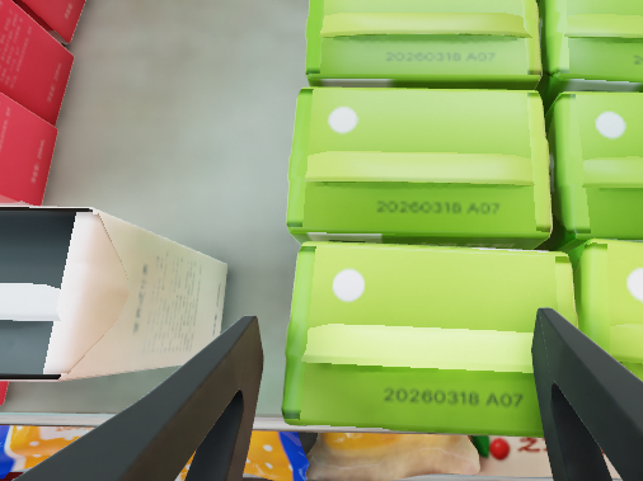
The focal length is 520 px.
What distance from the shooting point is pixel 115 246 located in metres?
0.146

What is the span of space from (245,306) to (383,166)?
0.417 feet

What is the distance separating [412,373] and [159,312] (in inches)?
3.53

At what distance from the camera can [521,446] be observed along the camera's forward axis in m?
0.350

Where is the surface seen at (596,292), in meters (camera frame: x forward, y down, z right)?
(0.112, 0.011, 0.062)

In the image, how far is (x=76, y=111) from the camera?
0.265 meters

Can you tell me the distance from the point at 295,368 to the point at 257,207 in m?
0.132

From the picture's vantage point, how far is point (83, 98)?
0.873ft

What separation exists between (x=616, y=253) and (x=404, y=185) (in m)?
0.051

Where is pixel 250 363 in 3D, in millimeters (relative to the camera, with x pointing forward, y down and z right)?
(115, 24, -13)

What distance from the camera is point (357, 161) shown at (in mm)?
127

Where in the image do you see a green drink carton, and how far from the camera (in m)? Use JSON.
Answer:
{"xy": [361, 358], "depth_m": 0.117}

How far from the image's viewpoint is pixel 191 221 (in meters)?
0.246

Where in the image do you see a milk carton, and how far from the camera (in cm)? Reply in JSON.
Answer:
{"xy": [51, 279], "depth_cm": 13.4}

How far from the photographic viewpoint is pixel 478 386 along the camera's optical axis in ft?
0.375

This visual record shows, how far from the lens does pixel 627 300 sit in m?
0.111

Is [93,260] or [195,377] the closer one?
[195,377]
